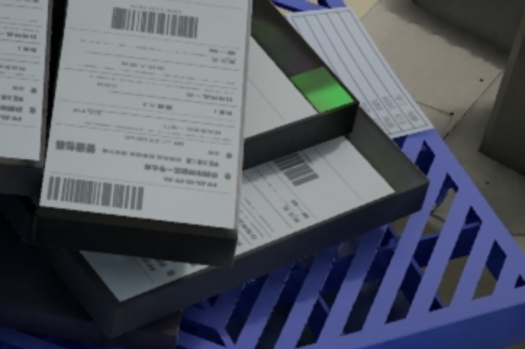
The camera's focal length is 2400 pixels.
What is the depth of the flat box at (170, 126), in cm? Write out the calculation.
Actual size: about 7.9 cm
Endpoints: (51, 113), (243, 134)
Apparent size = sqrt((243 - 51)^2 + (134 - 113)^2) = 193 px
Distance = focal length * actual size / apparent size = 2400 * 7.9 / 193 = 98.2 cm
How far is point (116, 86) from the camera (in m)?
0.991
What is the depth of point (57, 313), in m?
0.985
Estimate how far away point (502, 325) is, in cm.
104.7
